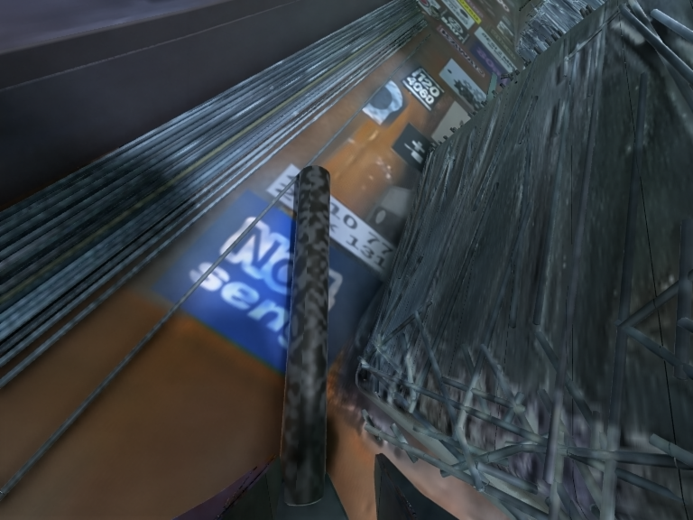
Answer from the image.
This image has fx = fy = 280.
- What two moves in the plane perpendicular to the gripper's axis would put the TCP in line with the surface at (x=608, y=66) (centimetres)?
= right by 11.6, up by 13.2
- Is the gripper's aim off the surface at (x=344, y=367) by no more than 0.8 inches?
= Yes.
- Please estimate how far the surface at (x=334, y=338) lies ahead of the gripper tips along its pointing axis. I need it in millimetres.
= 56
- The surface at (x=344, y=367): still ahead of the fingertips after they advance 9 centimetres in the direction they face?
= No.
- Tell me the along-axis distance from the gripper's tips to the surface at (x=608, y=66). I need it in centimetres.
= 6.6
